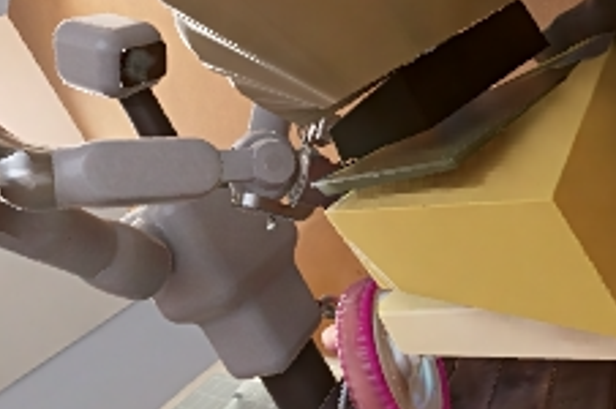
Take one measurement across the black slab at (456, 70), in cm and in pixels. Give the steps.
Real span ≈ 15.6 cm
Endpoints: (335, 152), (533, 19)
Span in pixels = √((533 − 335)² + (152 − 19)²) = 239 px
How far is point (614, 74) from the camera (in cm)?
29.9
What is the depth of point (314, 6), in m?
0.224
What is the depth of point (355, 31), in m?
0.240
